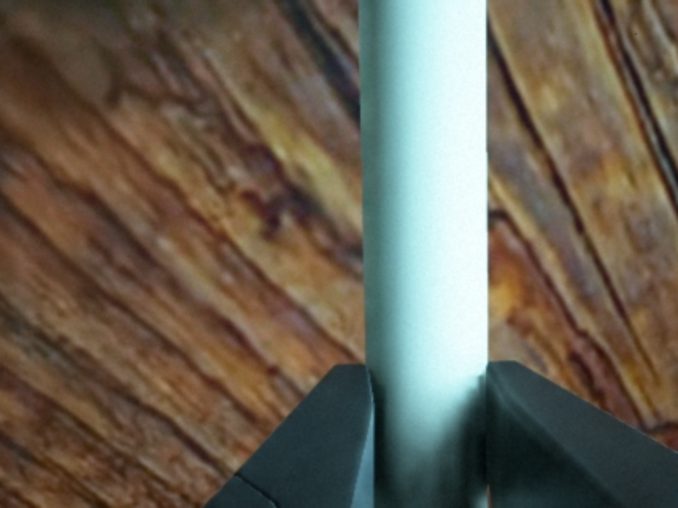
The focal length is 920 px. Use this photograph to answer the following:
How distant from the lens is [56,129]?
29.5 cm

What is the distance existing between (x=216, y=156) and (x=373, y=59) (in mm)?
215

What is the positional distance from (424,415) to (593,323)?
30.7 centimetres

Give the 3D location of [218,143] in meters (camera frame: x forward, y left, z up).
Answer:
(0.313, 0.041, 0.038)

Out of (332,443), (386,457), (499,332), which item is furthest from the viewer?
(499,332)

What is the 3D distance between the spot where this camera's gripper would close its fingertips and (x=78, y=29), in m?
0.21

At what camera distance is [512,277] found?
37.2 cm

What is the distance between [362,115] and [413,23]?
12 mm

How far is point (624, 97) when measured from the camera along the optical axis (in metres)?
0.35

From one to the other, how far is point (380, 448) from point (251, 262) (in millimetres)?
231

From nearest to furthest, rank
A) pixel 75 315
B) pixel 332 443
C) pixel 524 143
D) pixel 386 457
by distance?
pixel 332 443, pixel 386 457, pixel 75 315, pixel 524 143

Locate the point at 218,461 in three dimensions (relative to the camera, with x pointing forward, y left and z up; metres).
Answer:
(0.366, 0.048, -0.083)

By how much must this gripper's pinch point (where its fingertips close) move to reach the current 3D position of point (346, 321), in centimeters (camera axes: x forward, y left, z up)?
(24.3, 0.6, -0.8)

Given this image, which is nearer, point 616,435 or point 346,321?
point 616,435

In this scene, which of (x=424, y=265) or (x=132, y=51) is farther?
(x=132, y=51)

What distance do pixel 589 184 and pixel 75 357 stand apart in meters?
0.21

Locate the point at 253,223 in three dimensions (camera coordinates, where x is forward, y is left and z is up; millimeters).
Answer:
(328, 31, 11)

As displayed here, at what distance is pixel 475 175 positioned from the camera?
10.5 cm

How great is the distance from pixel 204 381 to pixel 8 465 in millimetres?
78

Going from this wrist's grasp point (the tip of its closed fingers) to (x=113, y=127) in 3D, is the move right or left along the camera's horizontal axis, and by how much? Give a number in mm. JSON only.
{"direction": "left", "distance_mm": 83}

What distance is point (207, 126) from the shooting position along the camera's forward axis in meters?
0.31

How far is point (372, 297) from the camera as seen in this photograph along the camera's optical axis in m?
0.11

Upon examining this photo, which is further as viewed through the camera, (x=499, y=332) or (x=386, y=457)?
(x=499, y=332)

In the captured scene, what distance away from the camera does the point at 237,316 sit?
0.34 metres

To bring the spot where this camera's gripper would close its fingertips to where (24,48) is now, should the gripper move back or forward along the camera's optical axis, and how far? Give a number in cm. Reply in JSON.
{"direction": "forward", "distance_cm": 16.8}

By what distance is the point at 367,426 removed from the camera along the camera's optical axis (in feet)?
0.30

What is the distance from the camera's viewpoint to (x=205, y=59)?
0.983 ft
